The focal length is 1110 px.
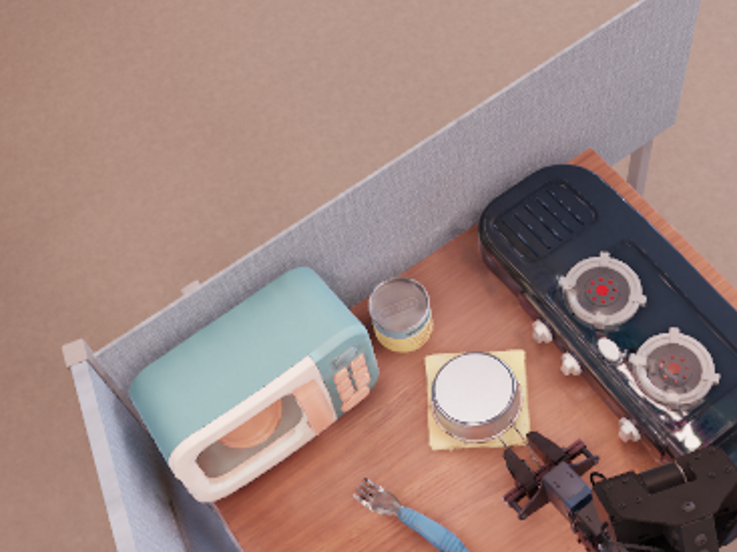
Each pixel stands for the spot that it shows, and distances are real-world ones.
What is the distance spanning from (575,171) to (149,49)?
1.43m

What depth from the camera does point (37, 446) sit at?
2.02 metres

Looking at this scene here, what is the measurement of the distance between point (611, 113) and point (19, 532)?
1.27 metres

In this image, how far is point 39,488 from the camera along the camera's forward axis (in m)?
1.98

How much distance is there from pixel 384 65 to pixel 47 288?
828mm

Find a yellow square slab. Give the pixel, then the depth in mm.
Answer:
(523, 420), 1166 mm

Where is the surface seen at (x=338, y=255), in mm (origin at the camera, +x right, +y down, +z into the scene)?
(-32, -21, 1178)

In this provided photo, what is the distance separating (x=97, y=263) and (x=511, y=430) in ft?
4.08

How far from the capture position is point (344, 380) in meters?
1.14

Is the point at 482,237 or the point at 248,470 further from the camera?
the point at 482,237

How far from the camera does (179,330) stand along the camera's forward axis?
1100 mm

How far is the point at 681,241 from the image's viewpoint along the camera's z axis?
1253mm

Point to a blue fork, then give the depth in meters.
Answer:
(378,506), 1.148 meters

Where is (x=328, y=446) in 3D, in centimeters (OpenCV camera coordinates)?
(-4.3, 18.2, 118.9)

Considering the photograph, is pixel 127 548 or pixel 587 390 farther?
pixel 587 390

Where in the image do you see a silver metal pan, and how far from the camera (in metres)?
(474,398), 1.147 metres

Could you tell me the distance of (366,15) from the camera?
240.4cm

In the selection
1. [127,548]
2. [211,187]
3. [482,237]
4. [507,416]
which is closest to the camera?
[127,548]

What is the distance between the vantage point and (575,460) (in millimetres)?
1150

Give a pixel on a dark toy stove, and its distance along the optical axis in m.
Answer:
(573,225), 1.232 m

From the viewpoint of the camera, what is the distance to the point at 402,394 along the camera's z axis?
3.959 ft
